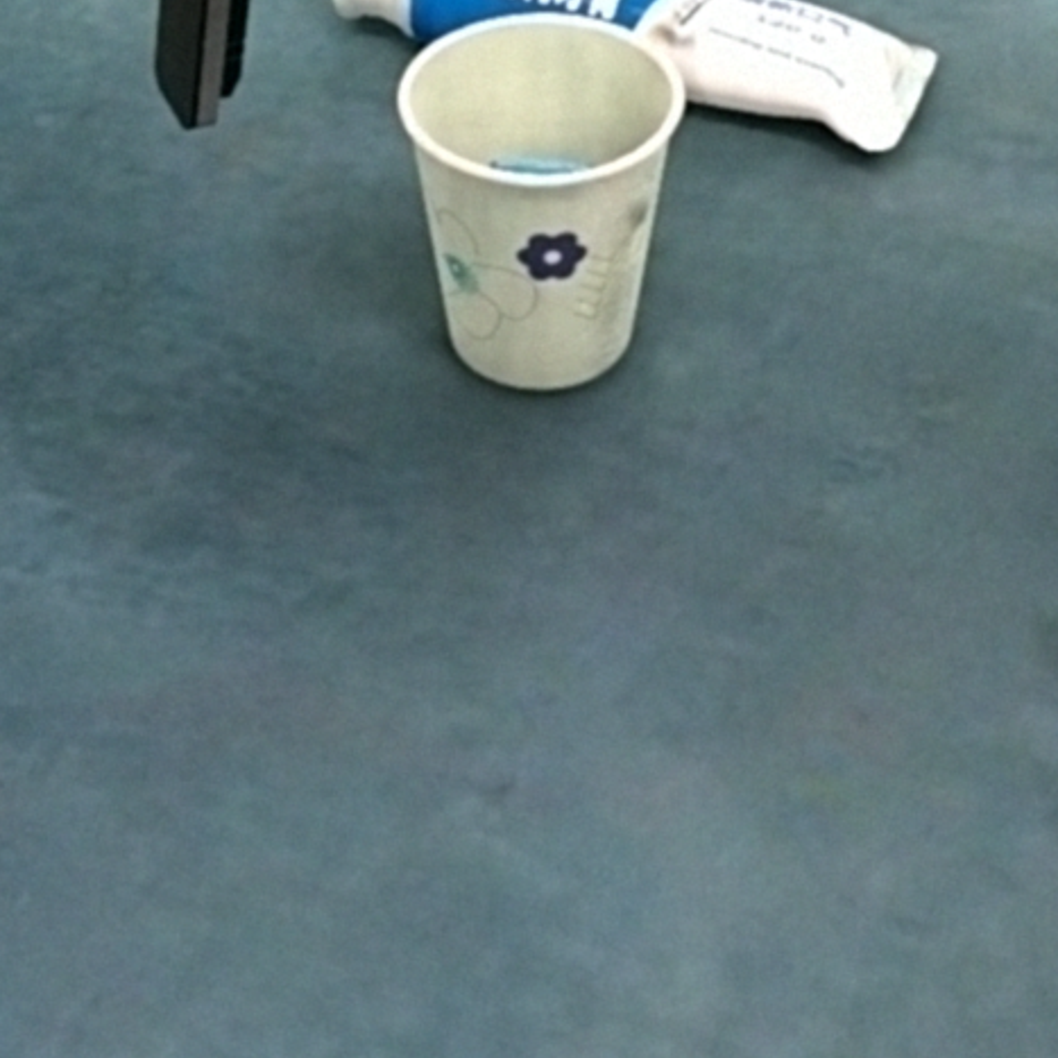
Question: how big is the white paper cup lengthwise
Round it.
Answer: 10 cm.

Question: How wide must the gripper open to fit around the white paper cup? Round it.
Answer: 6 cm.

